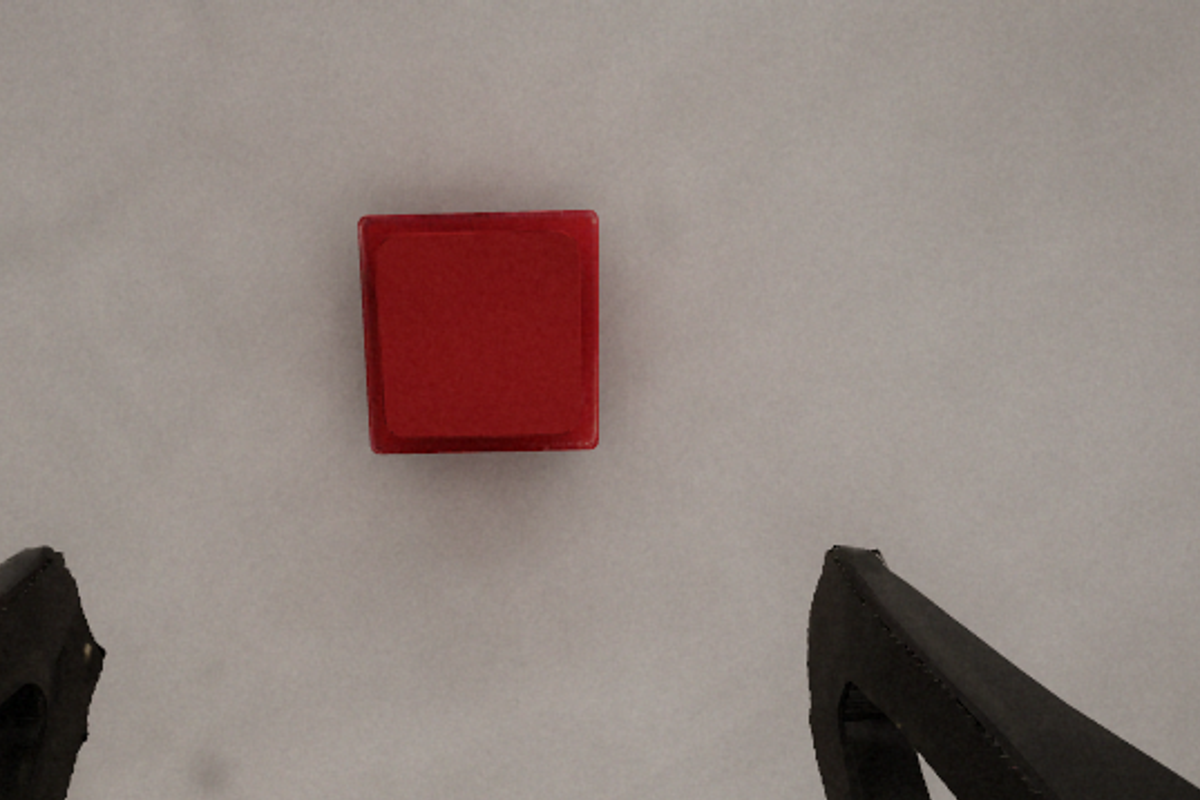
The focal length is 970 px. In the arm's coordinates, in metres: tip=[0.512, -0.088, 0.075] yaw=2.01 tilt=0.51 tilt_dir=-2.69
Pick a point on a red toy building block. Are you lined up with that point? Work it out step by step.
Red toy building block: pixel (468, 322)
Where the gripper would land: (474, 476)
Gap right in the picture: about 0.001 m
Gap up in the picture: about 0.027 m
Picture right, in the arm's axes = (cos(yaw), sin(yaw)) = (cos(2.01), sin(2.01)) = (-0.425, 0.905)
Picture up, in the arm's axes = (-sin(yaw), cos(yaw)) = (-0.905, -0.425)
Move = gap right * picture right + gap up * picture up = 0.001 * (-0.425, 0.905) + 0.027 * (-0.905, -0.425) = (-0.025, -0.011) m
Goal = tip + move = (0.512, -0.088) + (-0.025, -0.011) = (0.487, -0.099) m
Length of the move = sqrt((-0.025)^2 + (-0.011)^2) = 0.027 m
Lined up (within 0.02 m)? 0.027 >= 0.02, so no
